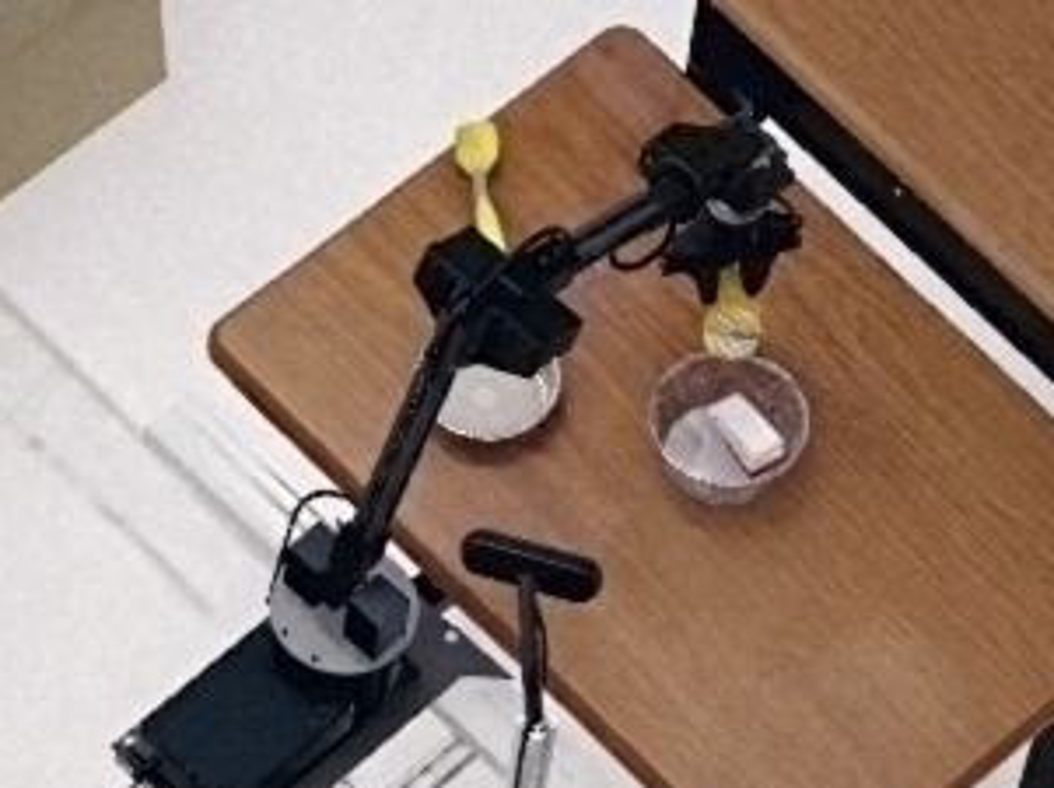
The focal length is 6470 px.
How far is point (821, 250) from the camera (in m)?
4.637
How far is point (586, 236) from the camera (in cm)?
423.0
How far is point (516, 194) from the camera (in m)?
4.635
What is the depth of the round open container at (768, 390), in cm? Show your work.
True size ~ 11.3 cm
Edges: (669, 479), (780, 367)
Size in pixels = sqrt((780 - 669)**2 + (479 - 367)**2) = 158 px
Depth = focal length * true size / size in pixels = 6470 * 11.3 / 158 = 462.7 cm
